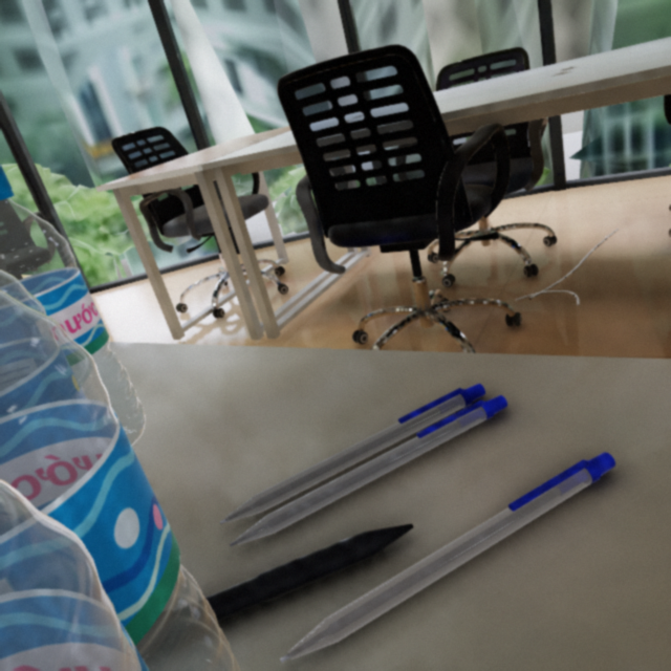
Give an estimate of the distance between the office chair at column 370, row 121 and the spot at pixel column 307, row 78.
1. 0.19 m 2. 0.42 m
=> 1
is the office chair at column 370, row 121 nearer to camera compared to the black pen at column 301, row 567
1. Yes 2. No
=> 2
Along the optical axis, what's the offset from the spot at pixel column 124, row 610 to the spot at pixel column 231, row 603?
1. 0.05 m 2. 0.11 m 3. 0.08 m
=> 3
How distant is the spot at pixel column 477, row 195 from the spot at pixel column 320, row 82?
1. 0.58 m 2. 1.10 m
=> 1
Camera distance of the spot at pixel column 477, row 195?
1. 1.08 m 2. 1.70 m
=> 2
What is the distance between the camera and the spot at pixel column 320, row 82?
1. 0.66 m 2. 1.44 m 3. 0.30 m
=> 2
